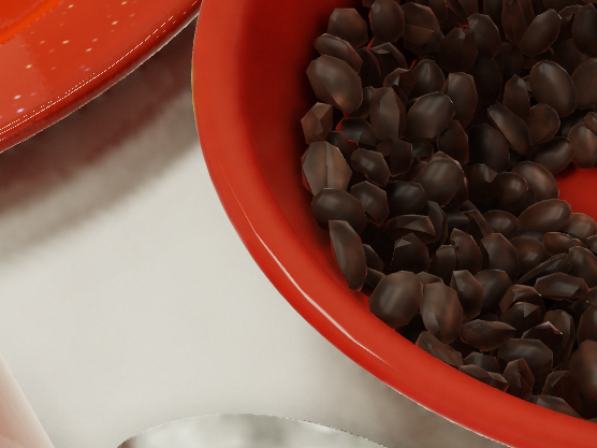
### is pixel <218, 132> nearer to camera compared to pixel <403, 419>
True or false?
True

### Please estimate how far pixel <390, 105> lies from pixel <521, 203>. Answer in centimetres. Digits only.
3

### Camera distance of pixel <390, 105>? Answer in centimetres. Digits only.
23

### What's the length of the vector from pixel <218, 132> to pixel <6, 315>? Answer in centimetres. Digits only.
7

